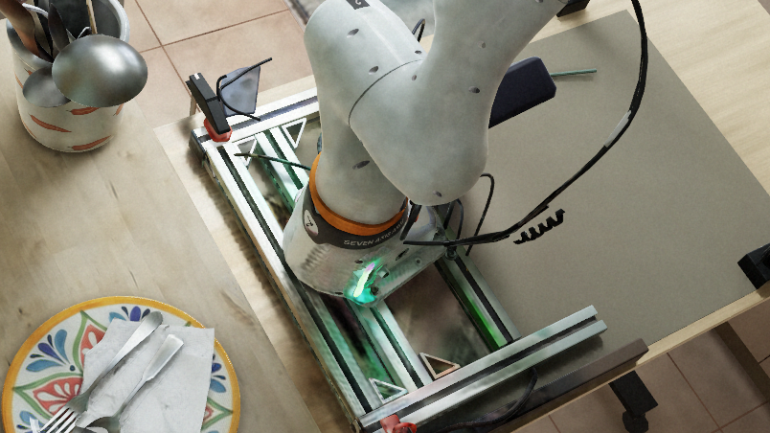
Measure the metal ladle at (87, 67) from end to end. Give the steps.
Actual size ≈ 9.5 cm
Edge pixels: (56, 57), (144, 86)
Size in the image = √((144 - 56)² + (86 - 57)²) = 93 px
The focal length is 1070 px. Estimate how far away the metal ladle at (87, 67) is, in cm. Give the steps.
Distance from the camera = focal length · actual size / size in the image = 1070 · 9.5 / 93 = 109.3 cm
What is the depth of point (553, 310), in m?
1.486
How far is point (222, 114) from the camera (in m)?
1.455
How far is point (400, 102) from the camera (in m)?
1.053
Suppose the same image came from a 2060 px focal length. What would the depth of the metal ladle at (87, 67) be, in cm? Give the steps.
Distance from the camera = focal length · actual size / size in the image = 2060 · 9.5 / 93 = 210.4 cm
